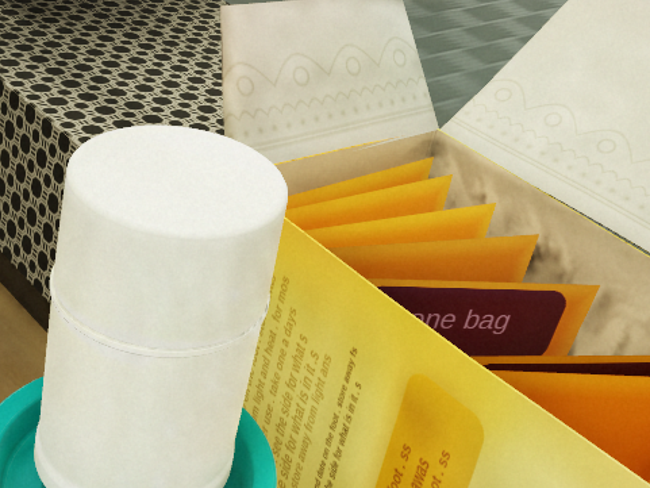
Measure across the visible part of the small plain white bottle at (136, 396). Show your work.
Real span ≈ 3.1 cm
Edges: (43, 384), (241, 410)
Apparent span = √((241 - 43)² + (410 - 384)²) = 200 px
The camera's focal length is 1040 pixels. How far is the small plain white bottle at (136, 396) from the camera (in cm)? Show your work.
Distance = focal length · real span / apparent span = 1040 · 3.1 / 200 = 16.1 cm
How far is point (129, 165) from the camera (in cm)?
15.0
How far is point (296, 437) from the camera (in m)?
0.21
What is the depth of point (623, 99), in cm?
25.7
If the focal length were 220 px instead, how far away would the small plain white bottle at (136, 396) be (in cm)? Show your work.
Distance = focal length · real span / apparent span = 220 · 3.1 / 200 = 3.4 cm
